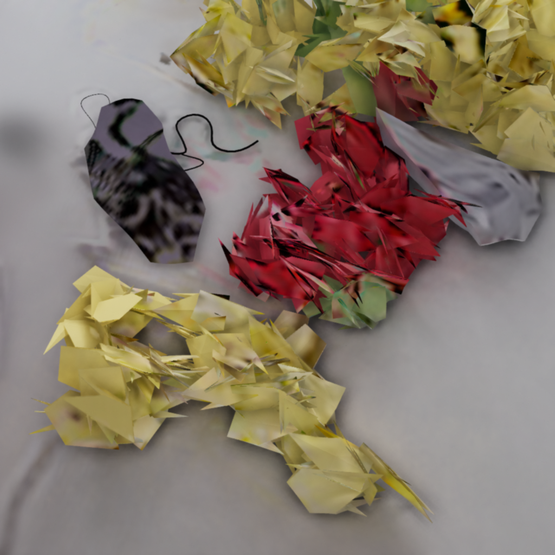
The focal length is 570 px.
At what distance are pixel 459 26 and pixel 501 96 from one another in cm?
5.9

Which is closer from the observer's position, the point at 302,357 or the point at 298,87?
the point at 302,357

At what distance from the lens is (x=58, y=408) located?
326mm

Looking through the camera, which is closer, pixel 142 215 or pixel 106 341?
pixel 106 341

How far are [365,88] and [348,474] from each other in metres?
0.30

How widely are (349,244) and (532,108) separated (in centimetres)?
16.3

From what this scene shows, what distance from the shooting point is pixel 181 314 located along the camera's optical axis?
37.8cm

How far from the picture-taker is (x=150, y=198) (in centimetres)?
43.6

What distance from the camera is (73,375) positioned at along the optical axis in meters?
0.34

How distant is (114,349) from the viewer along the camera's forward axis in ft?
1.14

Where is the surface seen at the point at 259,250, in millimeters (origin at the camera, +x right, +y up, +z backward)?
(-13, 20, -416)

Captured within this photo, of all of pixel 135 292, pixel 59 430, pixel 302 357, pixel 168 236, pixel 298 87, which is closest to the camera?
pixel 59 430

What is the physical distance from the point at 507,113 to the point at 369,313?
19.3cm

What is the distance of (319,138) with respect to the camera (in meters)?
0.45

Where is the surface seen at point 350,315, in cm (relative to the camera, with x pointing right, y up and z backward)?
(4.7, -2.5, -36.5)

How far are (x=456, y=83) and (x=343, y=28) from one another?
4.17 inches

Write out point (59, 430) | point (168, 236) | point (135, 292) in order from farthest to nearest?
point (168, 236) > point (135, 292) > point (59, 430)

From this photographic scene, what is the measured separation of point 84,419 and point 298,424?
0.13 metres

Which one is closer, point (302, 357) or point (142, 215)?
point (302, 357)

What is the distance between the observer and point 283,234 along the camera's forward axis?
1.317 ft

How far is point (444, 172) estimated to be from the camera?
0.42 m

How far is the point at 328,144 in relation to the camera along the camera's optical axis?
17.89 inches

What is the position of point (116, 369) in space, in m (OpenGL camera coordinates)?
(-0.089, -0.051, -0.315)
